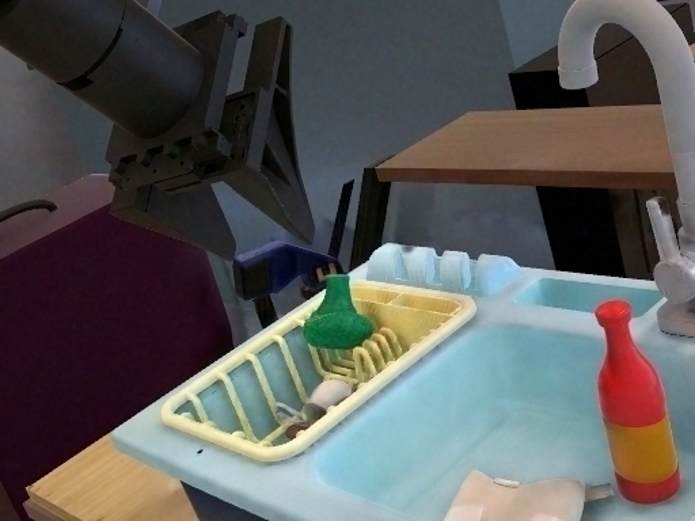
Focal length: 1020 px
**Distance of the spot at x=266, y=333 from the lens in centimetres? Answer in JSON.**
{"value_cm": 70.1}

**Along the viewing direction, how far away is the yellow dish rack at x=403, y=319 in centimetres? Answer in JSON.**
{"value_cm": 67.8}

**Please estimate how far the yellow dish rack at x=403, y=319 lies from the green broccoli at x=350, y=331. [centimetres] Answer in JSON.**
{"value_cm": 3.8}

**Is the spot at x=599, y=464 in front of the green broccoli at x=350, y=331, as seen from the camera? Answer in JSON.**
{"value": true}

**Which is nearer in depth, the red sauce bottle at x=618, y=380 or the spot at x=285, y=258? Answer in JSON.**
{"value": "red sauce bottle at x=618, y=380"}

**camera distance: the spot at x=238, y=415 less than the spot at x=247, y=99? Answer in JSON.**
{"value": false}

**depth from camera for the spot at x=208, y=172
[centimetres] Answer in JSON.**
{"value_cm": 52.4}

**what is distance of the spot at x=297, y=362 to the camera
[centimetres] Answer in JSON.**
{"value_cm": 71.3}

